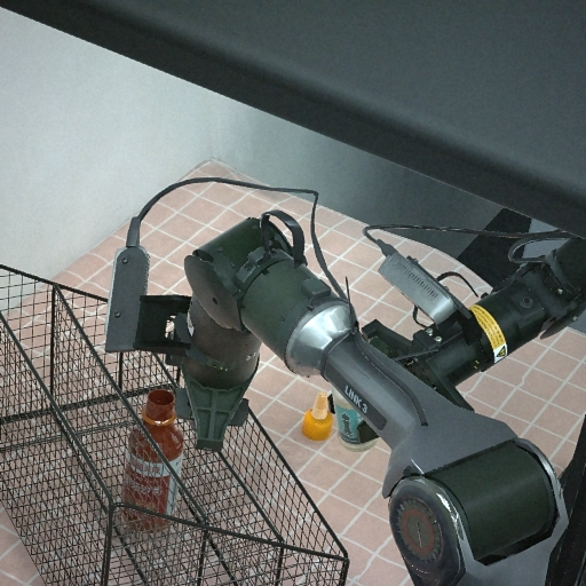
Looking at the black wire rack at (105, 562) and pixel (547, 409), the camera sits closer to the black wire rack at (105, 562).
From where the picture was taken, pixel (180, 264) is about 7 feet away.
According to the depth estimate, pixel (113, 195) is 7 feet from the camera.
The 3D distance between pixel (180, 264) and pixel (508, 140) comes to 5 feet.
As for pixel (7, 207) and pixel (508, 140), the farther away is pixel (7, 207).
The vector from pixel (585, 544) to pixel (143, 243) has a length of 3 feet.
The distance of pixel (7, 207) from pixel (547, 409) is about 2 feet.
